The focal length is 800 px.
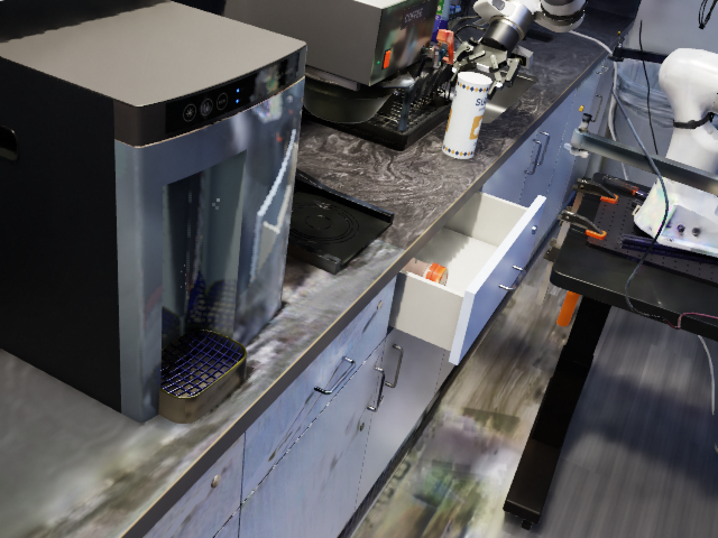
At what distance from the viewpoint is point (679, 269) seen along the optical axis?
168.7 cm

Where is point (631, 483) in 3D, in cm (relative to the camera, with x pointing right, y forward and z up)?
(76.3, 223.2, -60.2)

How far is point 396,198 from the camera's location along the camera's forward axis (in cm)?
159.0

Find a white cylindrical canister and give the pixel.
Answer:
(473,96)

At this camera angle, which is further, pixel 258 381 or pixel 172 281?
pixel 258 381

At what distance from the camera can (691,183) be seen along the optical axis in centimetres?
115.9

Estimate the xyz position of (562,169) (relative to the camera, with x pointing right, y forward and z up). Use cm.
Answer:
(76.2, 297.7, 37.1)

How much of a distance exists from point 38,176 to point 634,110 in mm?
2541

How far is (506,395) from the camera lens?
2478mm

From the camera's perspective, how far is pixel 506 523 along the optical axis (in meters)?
2.04

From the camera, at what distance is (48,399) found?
3.231 feet

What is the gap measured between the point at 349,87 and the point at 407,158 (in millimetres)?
610

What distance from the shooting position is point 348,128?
182.1 cm

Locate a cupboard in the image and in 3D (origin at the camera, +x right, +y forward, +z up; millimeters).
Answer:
[316,483], at (-78, 1468, -396)

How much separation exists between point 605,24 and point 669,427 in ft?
5.31

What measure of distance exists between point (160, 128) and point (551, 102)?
1.66m

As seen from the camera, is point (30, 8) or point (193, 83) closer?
point (193, 83)

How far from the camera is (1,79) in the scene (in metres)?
0.83

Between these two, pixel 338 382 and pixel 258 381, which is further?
pixel 338 382
